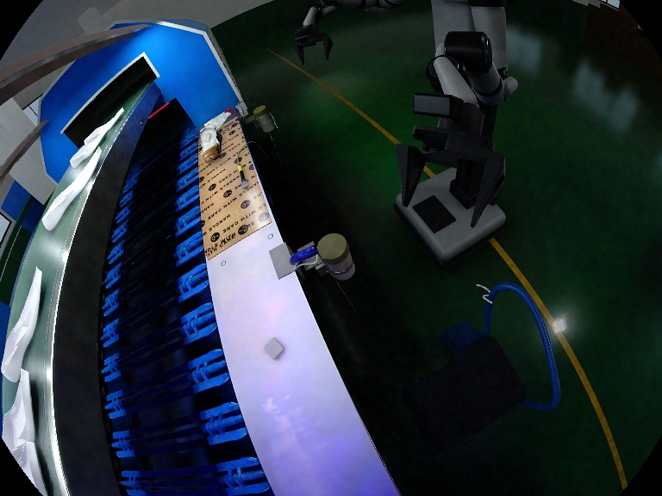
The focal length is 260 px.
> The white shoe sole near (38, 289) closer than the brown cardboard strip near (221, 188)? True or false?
true
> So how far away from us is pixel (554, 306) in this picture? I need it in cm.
103.1
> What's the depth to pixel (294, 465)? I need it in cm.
38.3
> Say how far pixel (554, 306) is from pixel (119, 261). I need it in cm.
236.6
